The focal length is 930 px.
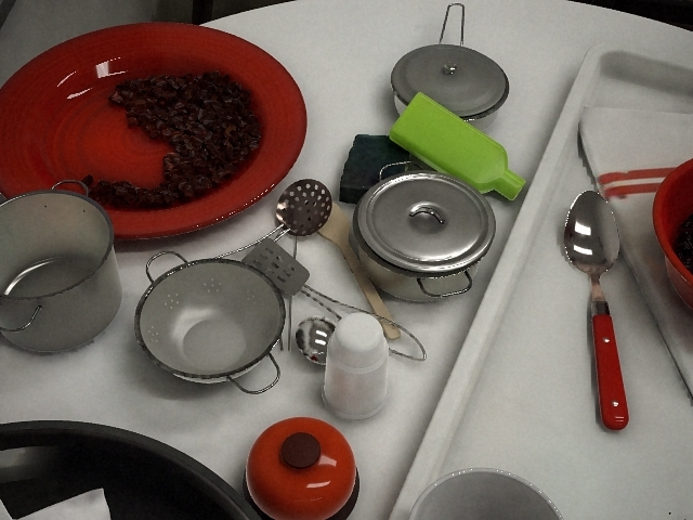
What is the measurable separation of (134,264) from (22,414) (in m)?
0.138

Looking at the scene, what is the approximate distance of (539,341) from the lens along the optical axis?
0.642 metres

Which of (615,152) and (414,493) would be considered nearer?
(414,493)

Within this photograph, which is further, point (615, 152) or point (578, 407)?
point (615, 152)

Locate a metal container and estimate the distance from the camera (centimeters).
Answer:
[47, 283], 66.9 centimeters

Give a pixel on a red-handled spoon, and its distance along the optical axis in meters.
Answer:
(580, 235), 0.699 meters

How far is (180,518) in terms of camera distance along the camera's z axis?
1.763 ft

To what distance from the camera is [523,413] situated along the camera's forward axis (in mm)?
605

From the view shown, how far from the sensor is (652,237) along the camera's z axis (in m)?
0.703

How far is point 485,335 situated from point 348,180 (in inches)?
7.05

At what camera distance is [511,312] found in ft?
2.155

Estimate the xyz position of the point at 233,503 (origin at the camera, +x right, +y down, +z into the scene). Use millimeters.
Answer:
(-61, 131, 503)

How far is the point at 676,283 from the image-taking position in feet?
2.120

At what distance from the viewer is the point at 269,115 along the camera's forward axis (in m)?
0.772

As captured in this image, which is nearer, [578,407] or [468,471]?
[468,471]

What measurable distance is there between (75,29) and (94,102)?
0.733m

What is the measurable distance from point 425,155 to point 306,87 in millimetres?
149

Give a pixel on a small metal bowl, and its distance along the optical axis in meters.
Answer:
(190, 321), 0.642 meters

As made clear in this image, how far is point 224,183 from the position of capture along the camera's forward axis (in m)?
0.734

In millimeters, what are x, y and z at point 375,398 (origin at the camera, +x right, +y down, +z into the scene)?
(18, 88, 593)
